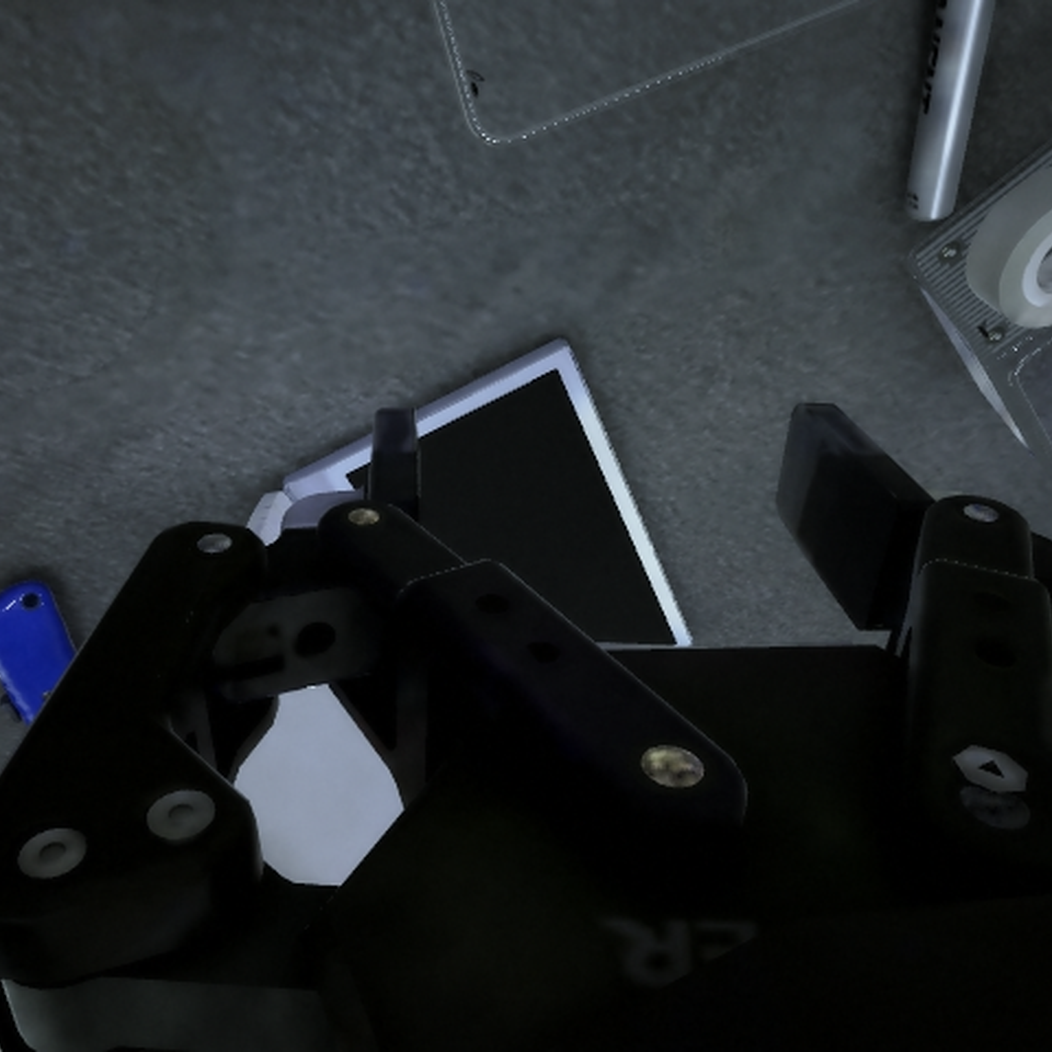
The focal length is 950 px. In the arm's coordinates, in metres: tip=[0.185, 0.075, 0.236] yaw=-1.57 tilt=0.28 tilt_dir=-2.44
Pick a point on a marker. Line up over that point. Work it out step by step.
Marker: at (952, 29)
Going straight down, the gripper lands at: (431, 147)
Offset right in the picture: about 0.152 m
Offset up in the picture: about 0.028 m
Picture right, in the arm's axes = (cos(yaw), sin(yaw)) = (cos(-1.57), sin(-1.57)) = (0.001, -1.000)
Picture up, in the arm's axes = (-sin(yaw), cos(yaw)) = (1.000, 0.001)
Move = offset right * picture right + offset up * picture up = 0.152 * (0.001, -1.000) + 0.028 * (1.000, 0.001) = (0.028, -0.152) m
Target = tip + move = (0.185, 0.075) + (0.028, -0.152) = (0.213, -0.077) m
Distance to move = sqrt(0.028^2 + (-0.152)^2) = 0.155 m
Already lined up (within 0.02 m)? 0.155 >= 0.02, so no
